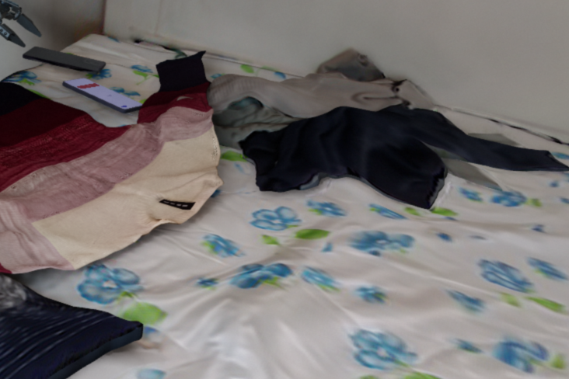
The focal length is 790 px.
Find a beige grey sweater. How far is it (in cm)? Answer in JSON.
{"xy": [364, 75], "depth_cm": 196.8}
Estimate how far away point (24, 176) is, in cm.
117.1
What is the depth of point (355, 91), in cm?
184.9
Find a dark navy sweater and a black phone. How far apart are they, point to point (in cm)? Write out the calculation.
Dark navy sweater: at (413, 146), depth ~ 158.3 cm
Black phone: at (71, 64), depth ~ 170.6 cm
Difference across the image ~ 74.6 cm
Depth difference = 170.6 - 158.3 = 12.3 cm
Straight-line distance = sqrt(difference across the image**2 + depth difference**2) = sqrt(74.6**2 + 12.3**2) = 75.6 cm
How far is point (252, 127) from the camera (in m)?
1.552
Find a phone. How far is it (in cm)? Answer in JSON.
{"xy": [128, 106], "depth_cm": 158.7}
